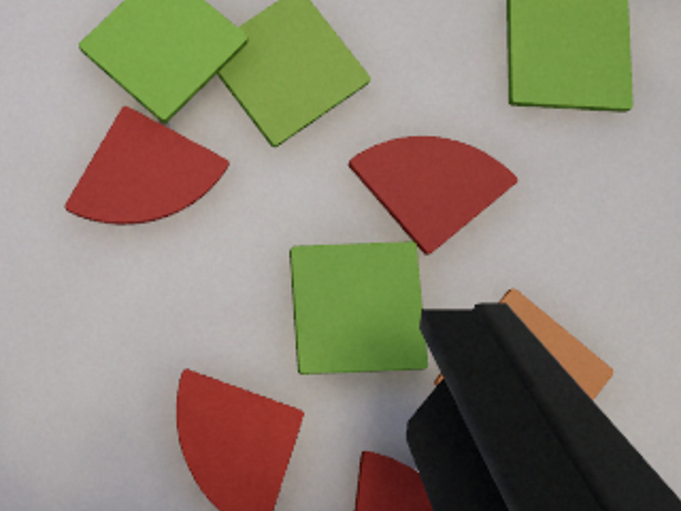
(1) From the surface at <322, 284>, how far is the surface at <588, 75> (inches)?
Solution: Estimated: 3 inches.
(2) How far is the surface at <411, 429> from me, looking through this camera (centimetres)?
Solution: 14 centimetres or so.
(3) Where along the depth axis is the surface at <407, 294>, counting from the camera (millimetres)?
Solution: 199 millimetres.
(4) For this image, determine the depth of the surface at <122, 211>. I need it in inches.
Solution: Its depth is about 7 inches.
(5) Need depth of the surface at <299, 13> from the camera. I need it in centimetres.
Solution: It's about 21 centimetres away.
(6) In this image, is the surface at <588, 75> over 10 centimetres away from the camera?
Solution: Yes.
